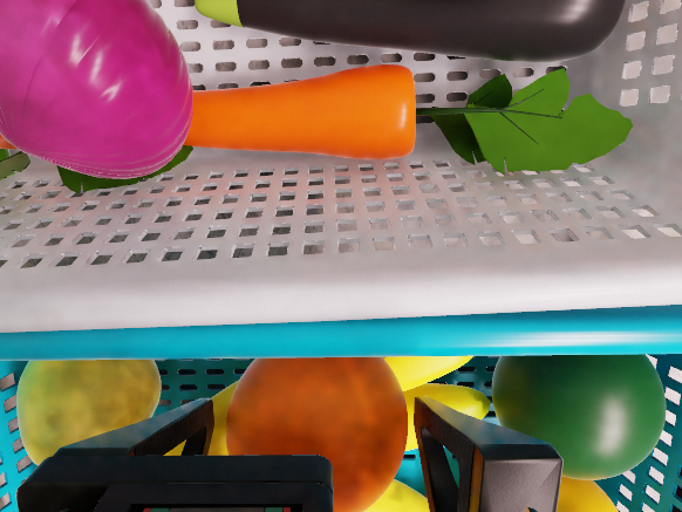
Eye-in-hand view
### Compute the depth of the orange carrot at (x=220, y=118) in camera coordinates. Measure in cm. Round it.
About 18 centimeters.

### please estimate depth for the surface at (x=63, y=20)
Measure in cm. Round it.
About 11 centimeters.

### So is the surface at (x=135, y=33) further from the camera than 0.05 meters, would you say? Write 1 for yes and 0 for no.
1

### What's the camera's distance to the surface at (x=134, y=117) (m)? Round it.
About 0.13 meters.

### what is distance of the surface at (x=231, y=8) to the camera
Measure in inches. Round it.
About 7 inches.

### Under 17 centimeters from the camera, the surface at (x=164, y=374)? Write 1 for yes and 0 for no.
0

